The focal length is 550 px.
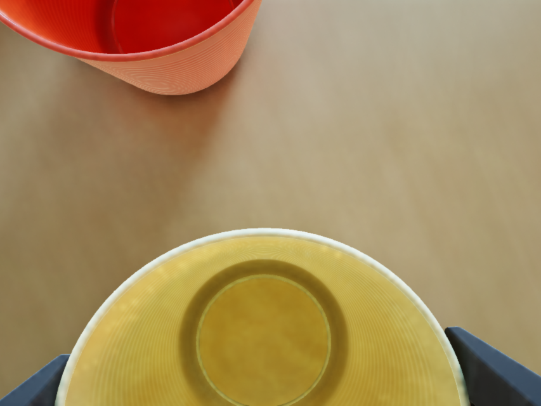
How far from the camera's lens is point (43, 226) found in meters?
0.194

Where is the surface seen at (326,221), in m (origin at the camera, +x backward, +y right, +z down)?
(-0.197, 0.020, 0.007)

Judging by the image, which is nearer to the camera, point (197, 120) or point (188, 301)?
point (188, 301)

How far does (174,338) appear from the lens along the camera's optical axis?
0.561ft

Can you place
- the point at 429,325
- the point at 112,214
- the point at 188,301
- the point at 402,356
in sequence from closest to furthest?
1. the point at 429,325
2. the point at 402,356
3. the point at 188,301
4. the point at 112,214

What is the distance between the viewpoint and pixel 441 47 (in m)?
0.200

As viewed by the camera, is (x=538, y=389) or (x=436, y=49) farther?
(x=436, y=49)

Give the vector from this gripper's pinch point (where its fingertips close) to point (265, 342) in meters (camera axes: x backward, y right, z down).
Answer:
(-0.065, 0.000, 0.012)

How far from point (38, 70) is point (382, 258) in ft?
0.459

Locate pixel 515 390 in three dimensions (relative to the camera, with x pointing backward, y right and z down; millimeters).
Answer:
(-81, 37, 28)

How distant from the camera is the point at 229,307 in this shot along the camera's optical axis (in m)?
0.179

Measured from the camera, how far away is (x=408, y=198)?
0.198m

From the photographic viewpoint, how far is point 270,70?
0.650 feet

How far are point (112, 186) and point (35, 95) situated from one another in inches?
1.66

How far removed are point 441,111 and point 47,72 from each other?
142mm

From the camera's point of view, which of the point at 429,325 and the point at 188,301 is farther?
the point at 188,301

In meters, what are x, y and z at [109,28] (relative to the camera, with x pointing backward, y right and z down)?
(-0.197, -0.057, -0.062)

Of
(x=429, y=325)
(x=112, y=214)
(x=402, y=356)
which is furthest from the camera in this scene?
(x=112, y=214)

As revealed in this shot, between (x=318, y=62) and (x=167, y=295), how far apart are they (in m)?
0.104

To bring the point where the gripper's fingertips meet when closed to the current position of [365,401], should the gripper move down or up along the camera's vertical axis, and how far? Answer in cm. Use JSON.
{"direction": "down", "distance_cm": 2.2}

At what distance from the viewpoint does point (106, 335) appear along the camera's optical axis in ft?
0.363

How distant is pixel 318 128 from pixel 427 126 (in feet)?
0.130

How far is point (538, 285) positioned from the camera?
19.8cm

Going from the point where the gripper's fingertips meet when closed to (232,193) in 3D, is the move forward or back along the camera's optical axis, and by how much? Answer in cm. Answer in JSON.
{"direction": "forward", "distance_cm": 8.3}

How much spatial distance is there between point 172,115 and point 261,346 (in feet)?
0.282

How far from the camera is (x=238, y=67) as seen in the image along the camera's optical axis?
0.198 m

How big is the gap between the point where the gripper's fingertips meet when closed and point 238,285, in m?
0.066
